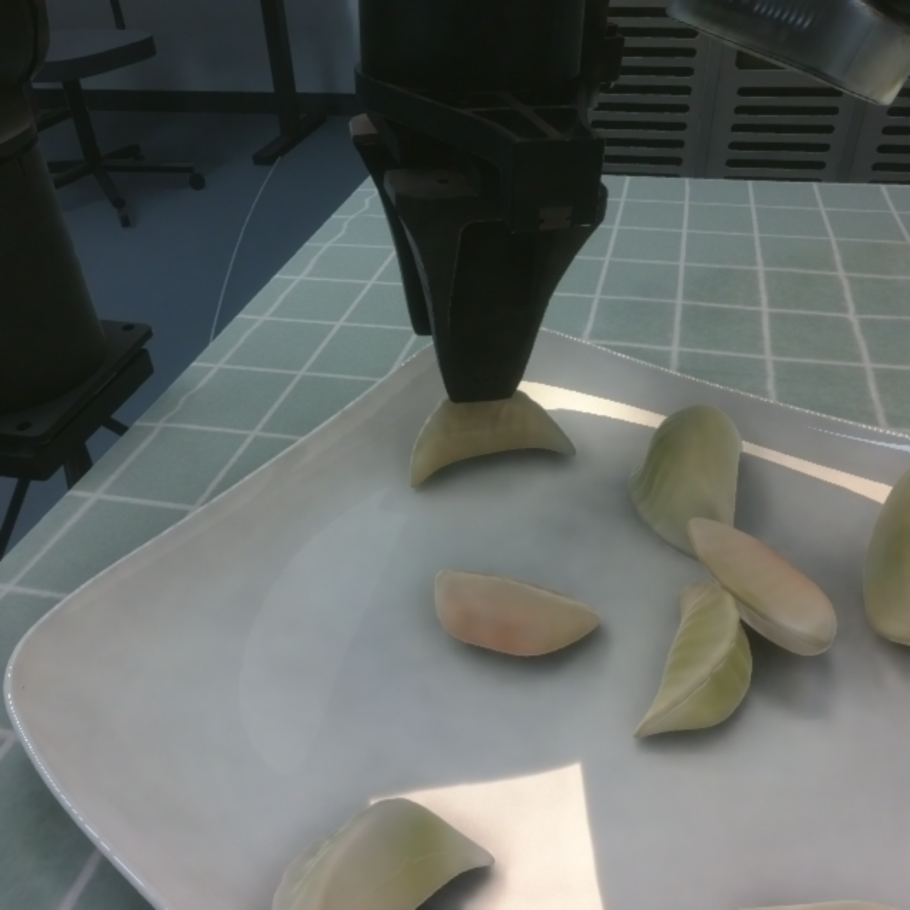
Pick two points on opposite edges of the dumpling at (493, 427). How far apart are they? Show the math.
True size ≈ 4.7 cm
Edges: (415, 444), (551, 416)
Size in pixels = √((551 − 415)² + (444 − 416)²) = 139 px
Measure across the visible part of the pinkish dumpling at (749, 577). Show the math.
True size ≈ 4.7 cm
Edges: (686, 526), (830, 643)
Size in pixels = √((830 − 686)² + (643 − 526)²) = 186 px
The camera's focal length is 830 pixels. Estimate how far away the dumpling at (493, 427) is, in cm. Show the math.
Distance = focal length × true size / size in pixels = 830 × 4.7 / 139 = 28.1 cm
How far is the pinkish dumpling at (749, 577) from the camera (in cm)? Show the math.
Distance = focal length × true size / size in pixels = 830 × 4.7 / 186 = 21.0 cm
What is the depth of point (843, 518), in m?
0.26
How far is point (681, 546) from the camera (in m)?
0.25
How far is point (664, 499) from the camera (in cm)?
25.3
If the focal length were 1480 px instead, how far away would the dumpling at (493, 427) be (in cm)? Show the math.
Distance = focal length × true size / size in pixels = 1480 × 4.7 / 139 = 50.0 cm
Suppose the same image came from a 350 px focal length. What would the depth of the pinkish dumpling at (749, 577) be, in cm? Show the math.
Distance = focal length × true size / size in pixels = 350 × 4.7 / 186 = 8.8 cm
